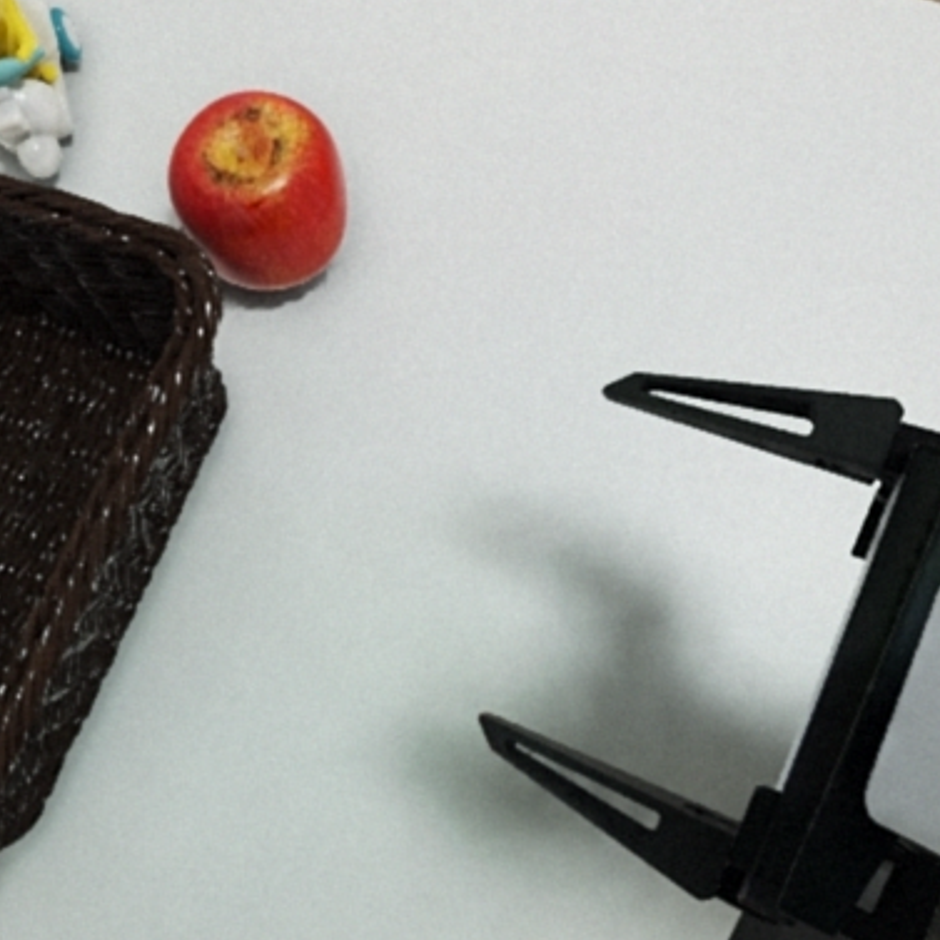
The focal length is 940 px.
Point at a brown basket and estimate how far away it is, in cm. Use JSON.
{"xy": [18, 243], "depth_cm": 39.3}
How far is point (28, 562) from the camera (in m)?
0.434
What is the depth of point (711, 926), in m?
0.362
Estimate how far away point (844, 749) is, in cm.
20.4
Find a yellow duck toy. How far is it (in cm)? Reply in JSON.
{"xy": [3, 33], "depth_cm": 43.8}
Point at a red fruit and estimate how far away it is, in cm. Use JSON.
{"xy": [248, 190], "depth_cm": 38.0}
